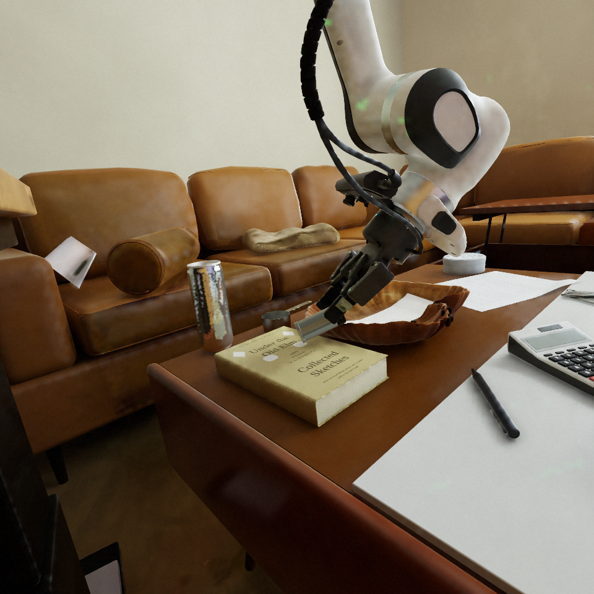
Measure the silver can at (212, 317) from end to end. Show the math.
Real span ≈ 15.4 cm
Endpoints: (203, 261), (218, 351)
Span in pixels = √((218 − 203)² + (351 − 261)²) = 91 px
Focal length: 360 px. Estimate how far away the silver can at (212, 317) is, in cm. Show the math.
Distance = focal length × real span ÷ span in pixels = 360 × 15.4 ÷ 91 = 60.9 cm
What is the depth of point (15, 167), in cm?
150.4
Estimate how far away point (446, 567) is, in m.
0.224
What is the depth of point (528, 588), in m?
0.207
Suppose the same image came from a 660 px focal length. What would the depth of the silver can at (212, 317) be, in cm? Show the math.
Distance = focal length × real span ÷ span in pixels = 660 × 15.4 ÷ 91 = 111.7 cm
